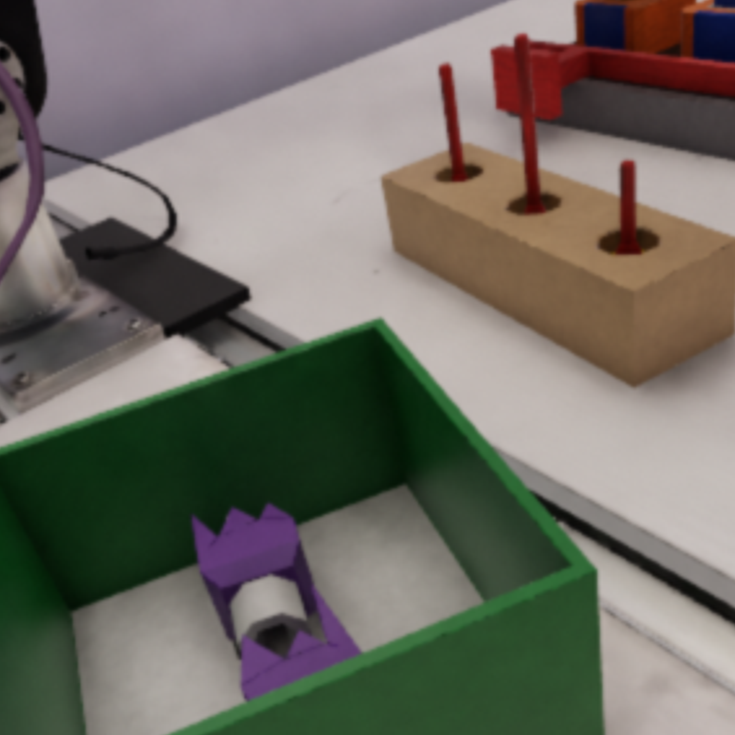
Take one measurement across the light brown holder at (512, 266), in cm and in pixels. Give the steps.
Physical span ≈ 7.4 cm
Opposite edges: (531, 329), (583, 184)
Span in pixels = √((583 − 531)² + (329 − 184)²) = 154 px
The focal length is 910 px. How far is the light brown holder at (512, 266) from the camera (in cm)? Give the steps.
Depth = focal length × physical span / span in pixels = 910 × 7.4 / 154 = 43.7 cm
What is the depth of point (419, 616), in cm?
27.3
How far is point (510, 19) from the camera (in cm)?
87.3
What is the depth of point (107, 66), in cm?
76.3
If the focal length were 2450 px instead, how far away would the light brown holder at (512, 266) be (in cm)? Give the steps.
Depth = focal length × physical span / span in pixels = 2450 × 7.4 / 154 = 117.7 cm
